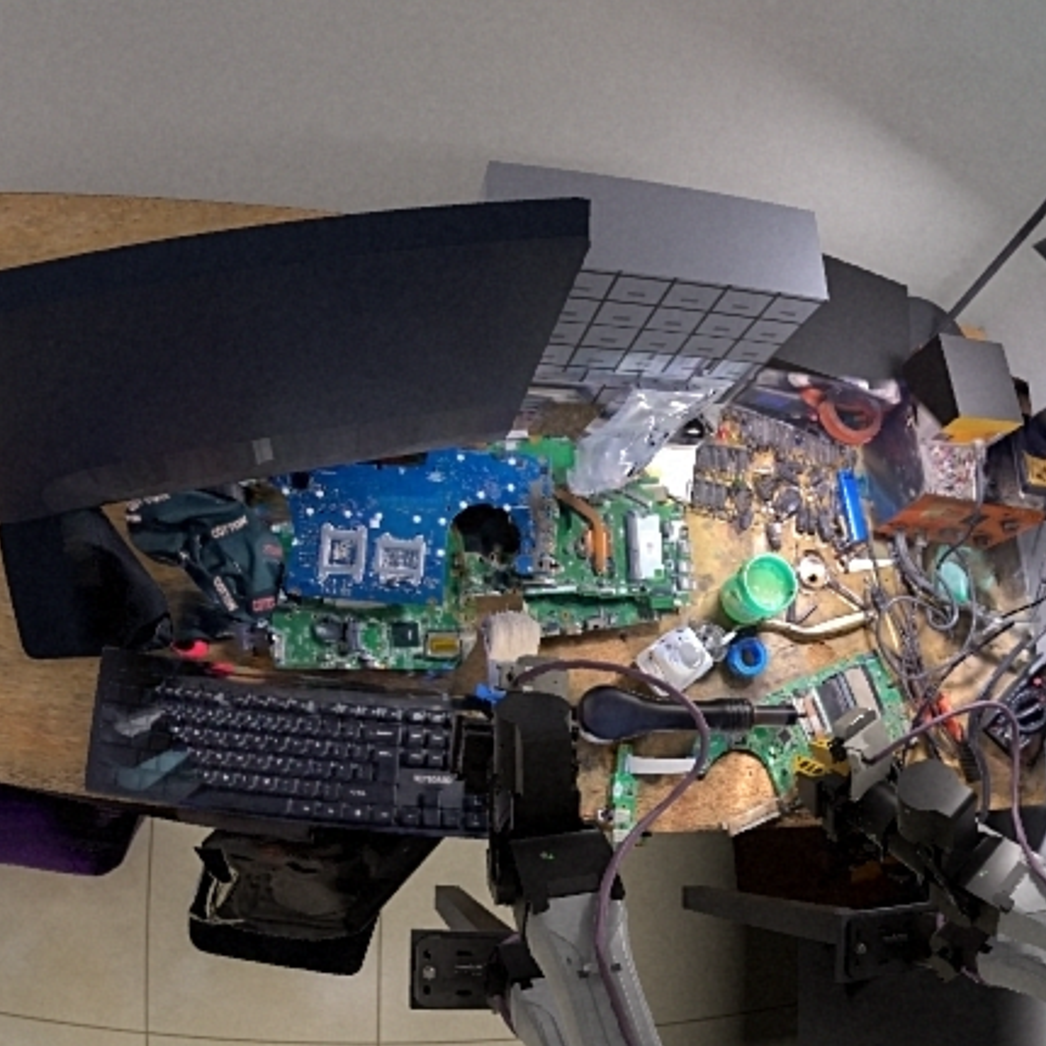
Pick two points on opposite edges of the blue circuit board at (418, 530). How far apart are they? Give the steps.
True size ≈ 14.7 cm
Edges: (408, 462), (429, 605)
Size in the image = sqrt((429 - 408)^2 + (605 - 462)^2) = 145 px
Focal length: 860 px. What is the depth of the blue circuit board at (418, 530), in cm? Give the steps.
Depth = focal length * true size / size in the image = 860 * 14.7 / 145 = 87.2 cm
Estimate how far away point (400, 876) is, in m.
1.269
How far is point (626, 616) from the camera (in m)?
0.884
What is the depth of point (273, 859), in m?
1.143
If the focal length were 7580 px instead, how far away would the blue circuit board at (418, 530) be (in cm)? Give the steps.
Depth = focal length * true size / size in the image = 7580 * 14.7 / 145 = 768.5 cm
